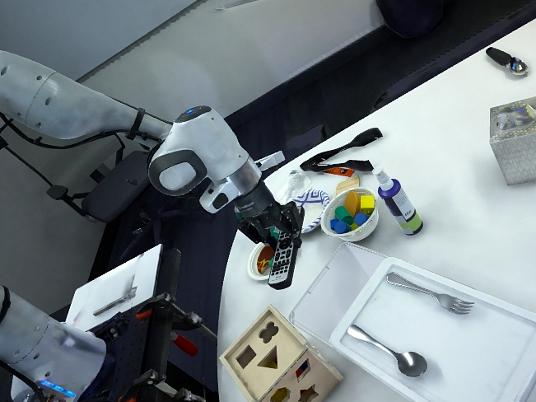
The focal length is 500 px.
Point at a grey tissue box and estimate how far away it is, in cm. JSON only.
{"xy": [522, 157], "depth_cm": 101.8}
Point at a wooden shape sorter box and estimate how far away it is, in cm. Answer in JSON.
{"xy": [252, 362], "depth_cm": 92.8}
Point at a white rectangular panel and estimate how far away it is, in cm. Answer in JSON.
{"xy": [113, 297], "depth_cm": 127.6}
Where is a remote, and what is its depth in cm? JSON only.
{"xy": [281, 279], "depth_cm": 99.3}
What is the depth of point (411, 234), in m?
1.118
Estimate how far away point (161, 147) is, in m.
0.935
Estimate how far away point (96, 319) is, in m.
1.247
